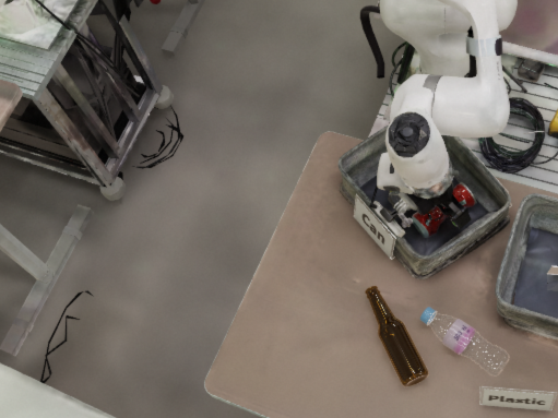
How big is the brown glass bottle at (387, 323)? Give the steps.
True size ≈ 19.5 cm
Edge pixels: (369, 287), (417, 383)
Size in pixels = √((417 − 369)² + (383 − 287)²) = 107 px
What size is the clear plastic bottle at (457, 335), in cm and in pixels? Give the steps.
True size ≈ 15.4 cm
Edge pixels: (430, 317), (504, 367)
Size in pixels = √((504 − 430)² + (367 − 317)²) = 89 px
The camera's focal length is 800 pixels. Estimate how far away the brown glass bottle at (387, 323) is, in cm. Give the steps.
Depth = focal length × true size / size in pixels = 800 × 19.5 / 107 = 145.8 cm
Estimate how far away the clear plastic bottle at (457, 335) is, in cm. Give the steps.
Depth = focal length × true size / size in pixels = 800 × 15.4 / 89 = 138.4 cm
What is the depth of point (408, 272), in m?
1.537
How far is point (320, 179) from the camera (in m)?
1.663
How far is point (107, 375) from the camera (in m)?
2.477
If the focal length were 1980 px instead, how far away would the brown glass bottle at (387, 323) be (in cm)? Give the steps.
Depth = focal length × true size / size in pixels = 1980 × 19.5 / 107 = 360.8 cm
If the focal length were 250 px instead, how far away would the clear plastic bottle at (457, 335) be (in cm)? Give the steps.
Depth = focal length × true size / size in pixels = 250 × 15.4 / 89 = 43.3 cm
